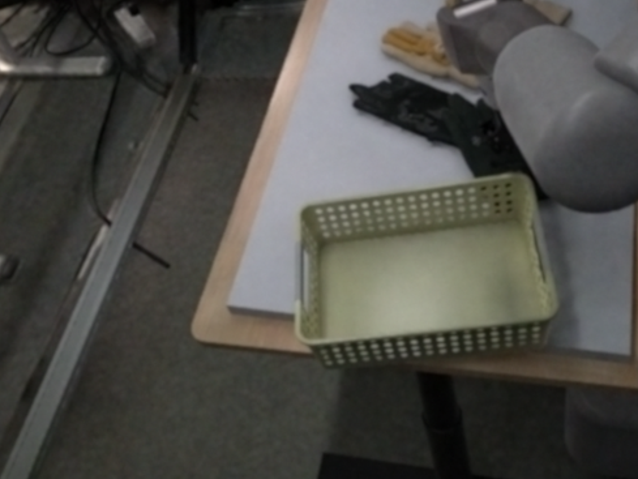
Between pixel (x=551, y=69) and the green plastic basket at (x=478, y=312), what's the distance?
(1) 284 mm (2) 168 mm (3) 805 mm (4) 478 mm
4
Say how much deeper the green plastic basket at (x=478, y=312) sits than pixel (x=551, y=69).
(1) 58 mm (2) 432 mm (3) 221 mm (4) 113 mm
2
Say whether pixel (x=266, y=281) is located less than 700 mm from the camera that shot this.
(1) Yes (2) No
2
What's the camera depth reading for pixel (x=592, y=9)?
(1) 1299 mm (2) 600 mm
1
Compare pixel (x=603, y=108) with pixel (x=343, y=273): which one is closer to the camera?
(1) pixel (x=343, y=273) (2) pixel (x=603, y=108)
2
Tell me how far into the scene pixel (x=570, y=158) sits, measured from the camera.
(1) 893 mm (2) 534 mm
2
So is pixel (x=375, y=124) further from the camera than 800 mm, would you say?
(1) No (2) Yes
2
